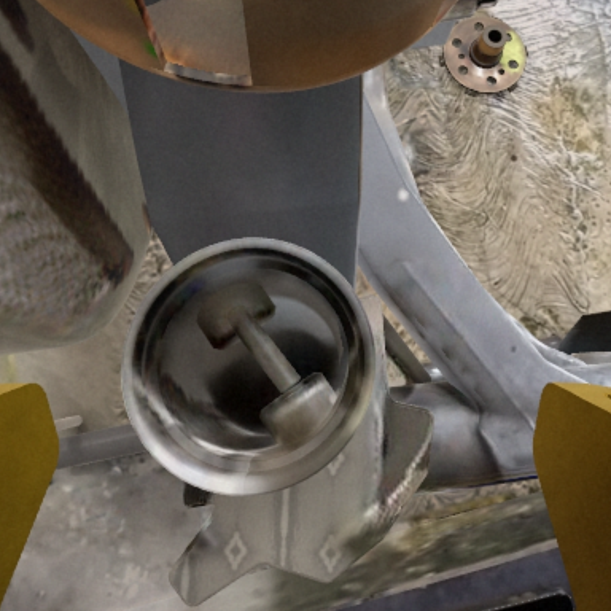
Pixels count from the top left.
Distance, please: fingertips to the silver metal cylinder at pixel column 231, row 357. Answer: 10.6 centimeters
sideways + vertical offset from gripper axis to the spot at column 497, row 422 Answer: right 7.9 centimeters and down 9.8 centimeters
How far are the gripper fingertips from the spot at column 387, row 392? Answer: 11.4 centimeters
